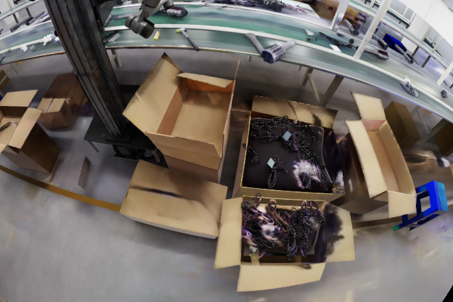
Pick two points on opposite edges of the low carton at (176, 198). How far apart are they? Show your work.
True size ≈ 32.4 cm
Endpoints: (167, 229), (184, 173)
Apparent size = √((184 - 167)² + (229 - 173)²) = 59 px
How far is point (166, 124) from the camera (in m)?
0.97
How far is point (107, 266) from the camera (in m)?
0.99
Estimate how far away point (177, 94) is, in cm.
105.5
